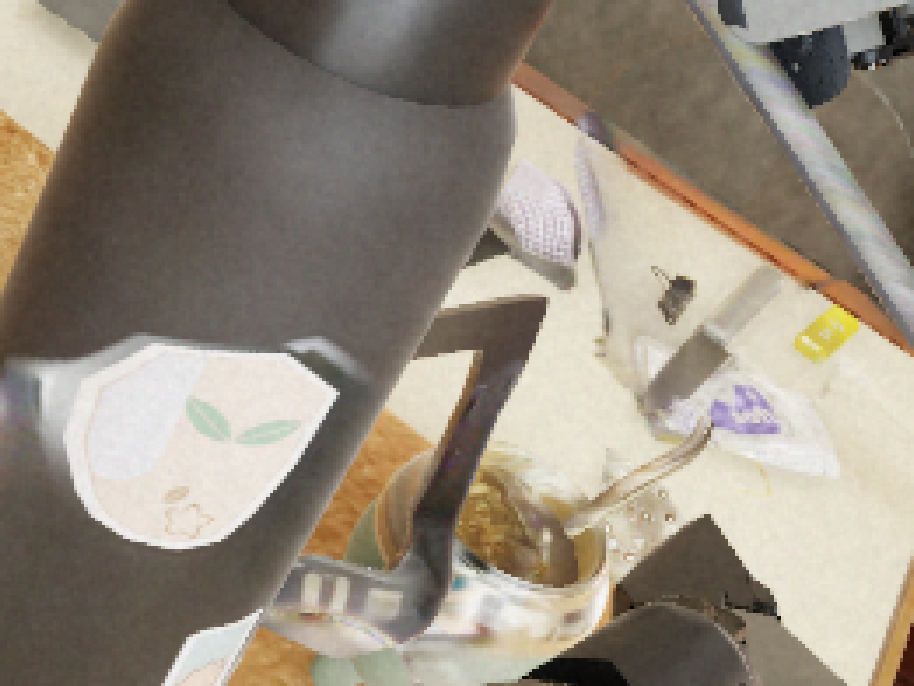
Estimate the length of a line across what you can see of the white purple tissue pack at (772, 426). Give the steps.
True span ≈ 8.1 cm
Edge pixels: (693, 395), (836, 452)
Apparent span = √((836 − 693)² + (452 − 395)²) = 154 px
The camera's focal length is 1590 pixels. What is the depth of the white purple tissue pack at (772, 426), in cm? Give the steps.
Depth = focal length × true span ÷ apparent span = 1590 × 8.1 ÷ 154 = 83.6 cm
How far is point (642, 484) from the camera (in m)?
0.509
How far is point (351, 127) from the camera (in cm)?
31.4
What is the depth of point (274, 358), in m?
0.337
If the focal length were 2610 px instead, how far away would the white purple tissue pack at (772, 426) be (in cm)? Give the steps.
Depth = focal length × true span ÷ apparent span = 2610 × 8.1 ÷ 154 = 137.3 cm
